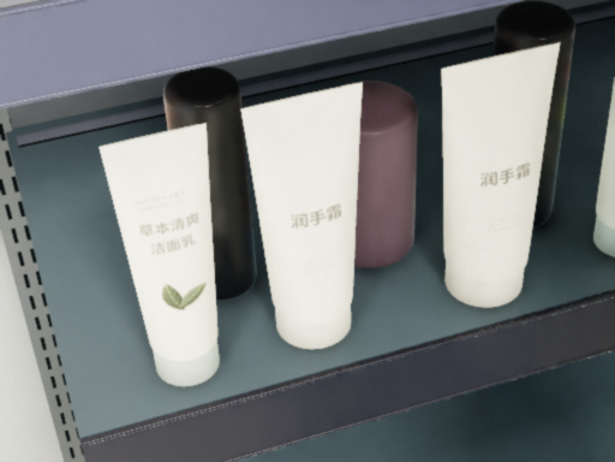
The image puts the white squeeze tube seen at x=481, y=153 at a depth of 26 inches.
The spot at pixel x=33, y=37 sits 19 inches from the camera.
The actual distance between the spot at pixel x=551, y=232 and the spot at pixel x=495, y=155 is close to 5 inches.
